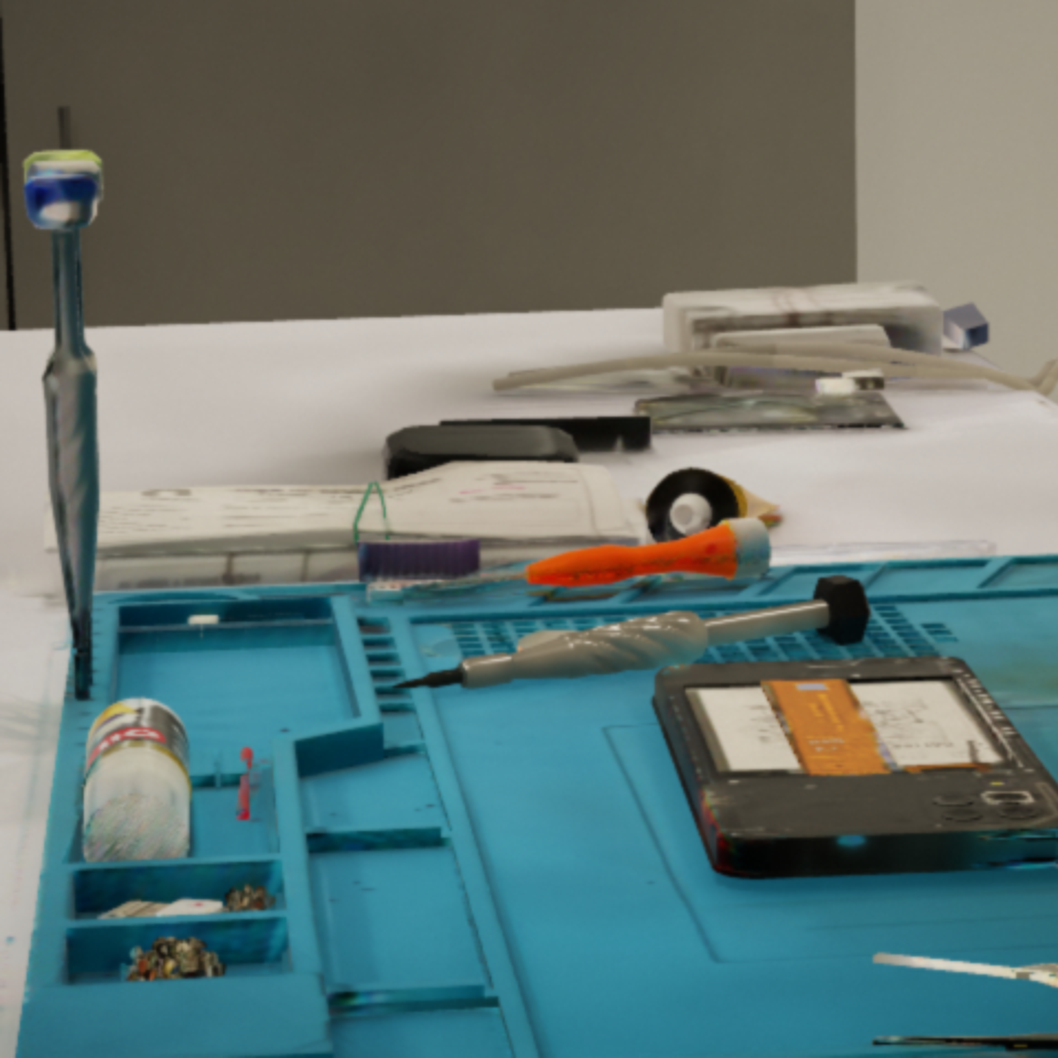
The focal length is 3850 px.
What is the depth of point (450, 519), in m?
1.086
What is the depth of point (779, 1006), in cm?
67.9
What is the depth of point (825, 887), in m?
0.755
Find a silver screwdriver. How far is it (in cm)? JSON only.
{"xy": [684, 644], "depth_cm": 95.2}
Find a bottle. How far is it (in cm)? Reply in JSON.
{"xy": [142, 774], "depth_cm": 76.4}
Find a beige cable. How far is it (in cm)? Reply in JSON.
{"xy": [1045, 386], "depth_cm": 143.9}
